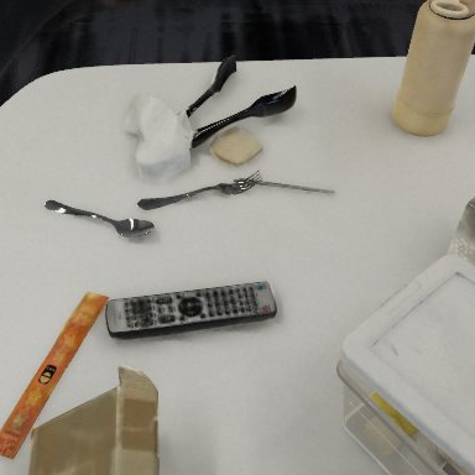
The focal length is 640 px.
Prompt: Actual length of the remote, please. Roughly is fine. Say it as you would aloud.
Response: Eight inches

Prompt: Tell me if the remote would slide into a 1 inch opening without touching the sides. (yes/no)
Response: No

Prompt: how far away is the white tissue at 158,150 from the camera in this shot
Roughly is fine. Say it as you would aloud.
Response: Thirty-seven inches

Prompt: Please report the distance between the lens and the remote. Roughly is fine. Say it as you would aloud.
Response: Thirty-one inches

